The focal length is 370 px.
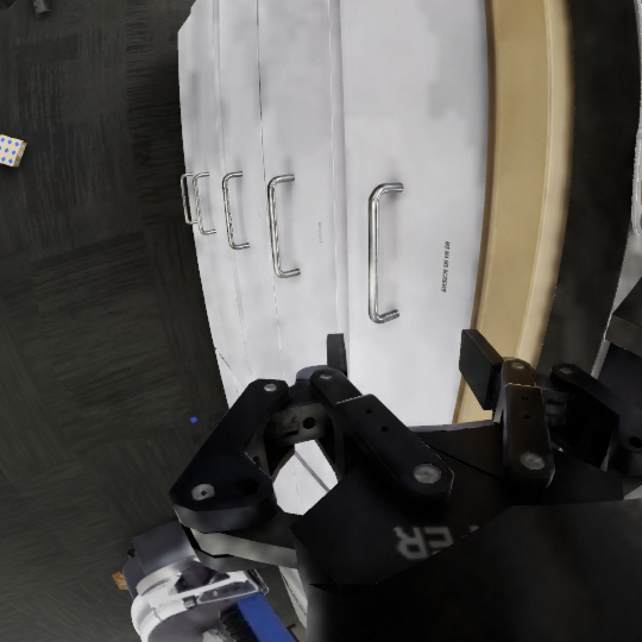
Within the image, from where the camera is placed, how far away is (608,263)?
14.3 centimetres

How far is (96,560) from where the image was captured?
1012 millimetres

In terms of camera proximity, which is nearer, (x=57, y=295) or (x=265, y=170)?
(x=265, y=170)

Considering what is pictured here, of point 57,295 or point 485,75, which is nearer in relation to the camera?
point 485,75

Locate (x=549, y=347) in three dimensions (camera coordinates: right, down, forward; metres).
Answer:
(0.136, 0.016, 0.188)

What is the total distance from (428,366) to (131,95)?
85.2 centimetres

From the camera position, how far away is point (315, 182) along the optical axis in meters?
0.314

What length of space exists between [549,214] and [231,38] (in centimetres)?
45.6

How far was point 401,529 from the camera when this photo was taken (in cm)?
6.3

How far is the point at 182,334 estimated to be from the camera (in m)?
0.959

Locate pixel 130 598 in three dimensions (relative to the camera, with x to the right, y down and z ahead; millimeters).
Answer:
(-887, 1253, 1166)

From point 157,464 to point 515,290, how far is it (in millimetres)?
1182

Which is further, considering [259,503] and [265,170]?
[265,170]

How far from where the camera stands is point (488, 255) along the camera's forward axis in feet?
0.617

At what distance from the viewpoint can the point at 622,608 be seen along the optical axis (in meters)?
0.020

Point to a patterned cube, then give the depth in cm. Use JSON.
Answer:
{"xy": [11, 153], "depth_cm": 51.0}

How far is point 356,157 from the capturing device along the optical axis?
273 millimetres

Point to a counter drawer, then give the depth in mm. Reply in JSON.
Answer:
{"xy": [294, 132], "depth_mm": 319}

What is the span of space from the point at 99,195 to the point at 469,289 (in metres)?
0.826
